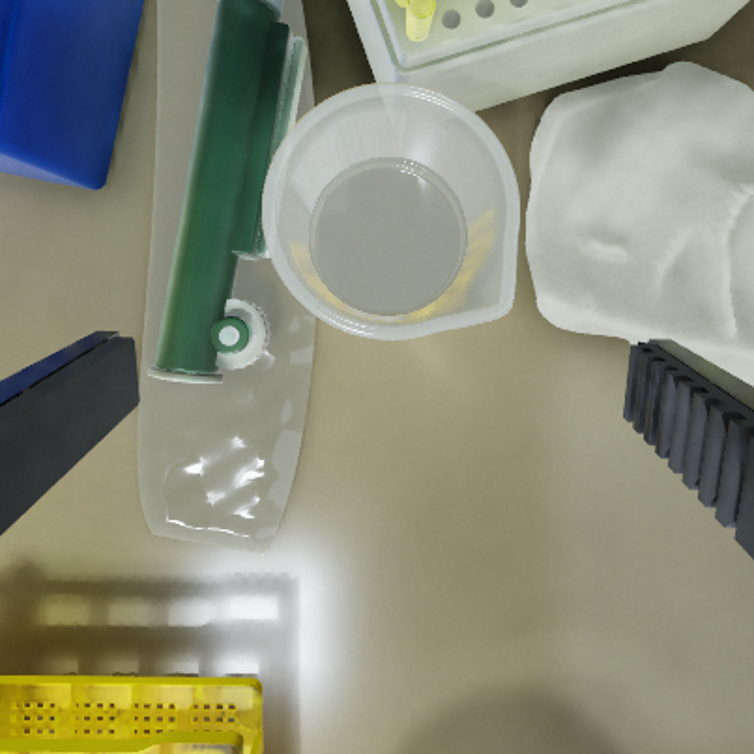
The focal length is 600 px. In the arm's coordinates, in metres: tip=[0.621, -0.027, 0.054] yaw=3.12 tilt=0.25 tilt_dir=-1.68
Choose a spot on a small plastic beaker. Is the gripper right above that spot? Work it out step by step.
Small plastic beaker: at (378, 186)
Going straight down, the gripper lands at: (379, 343)
Gap right in the picture ≈ 0.000 m
Gap up in the picture ≈ 0.051 m
Picture right, in the arm's axes = (cos(yaw), sin(yaw)) = (cos(3.12), sin(3.12)) = (-1.000, 0.022)
Picture up, in the arm's axes = (-sin(yaw), cos(yaw)) = (-0.022, -1.000)
Move = gap right · picture right + gap up · picture up = 0.000 · (-1.000, 0.022) + 0.051 · (-0.022, -1.000) = (-0.001, -0.051) m
Target = tip + move = (0.621, -0.027) + (-0.001, -0.051) = (0.620, -0.078) m
Length of the move = √((-0.001)² + (-0.051)²) = 0.051 m
Lined up (within 0.02 m)? 0.051 ≥ 0.02, so no
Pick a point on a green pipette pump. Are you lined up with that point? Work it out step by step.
Green pipette pump: at (272, 79)
Going straight down, the gripper lands at: (379, 343)
Gap right in the picture ≈ -0.035 m
Gap up in the picture ≈ 0.083 m
Picture right, in the arm's axes = (cos(yaw), sin(yaw)) = (cos(3.12), sin(3.12)) = (-1.000, 0.022)
Picture up, in the arm's axes = (-sin(yaw), cos(yaw)) = (-0.022, -1.000)
Move = gap right · picture right + gap up · picture up = -0.035 · (-1.000, 0.022) + 0.083 · (-0.022, -1.000) = (0.033, -0.084) m
Target = tip + move = (0.621, -0.027) + (0.033, -0.084) = (0.654, -0.111) m
Length of the move = √(0.033² + (-0.084)²) = 0.090 m
Lined up (within 0.02 m)? 0.090 ≥ 0.02, so no
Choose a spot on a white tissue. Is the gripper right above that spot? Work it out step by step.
White tissue: at (695, 193)
Going straight down, the gripper lands at: (379, 343)
Gap right in the picture ≈ 0.105 m
Gap up in the picture ≈ 0.051 m
Picture right, in the arm's axes = (cos(yaw), sin(yaw)) = (cos(3.12), sin(3.12)) = (-1.000, 0.022)
Picture up, in the arm's axes = (-sin(yaw), cos(yaw)) = (-0.022, -1.000)
Move = gap right · picture right + gap up · picture up = 0.105 · (-1.000, 0.022) + 0.051 · (-0.022, -1.000) = (-0.106, -0.049) m
Target = tip + move = (0.621, -0.027) + (-0.106, -0.049) = (0.515, -0.076) m
Length of the move = √((-0.106)² + (-0.049)²) = 0.117 m
Lined up (within 0.02 m)? 0.117 ≥ 0.02, so no
